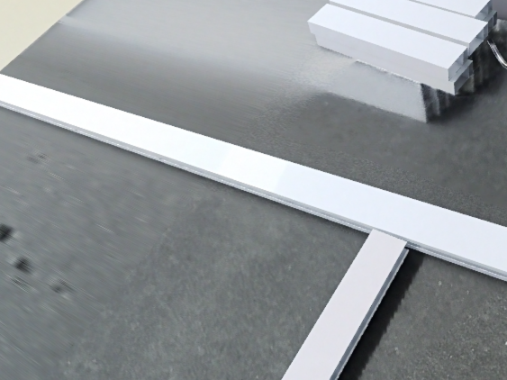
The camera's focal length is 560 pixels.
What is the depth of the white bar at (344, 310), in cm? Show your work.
Physical span ≈ 7.8 cm
Edge pixels: (329, 301), (368, 325)
Apparent span = √((368 − 329)² + (325 − 301)²) = 46 px
Depth = focal length × physical span / apparent span = 560 × 7.8 / 46 = 95.0 cm
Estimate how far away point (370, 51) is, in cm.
136.1
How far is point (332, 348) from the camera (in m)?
0.935
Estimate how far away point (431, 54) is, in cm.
126.2
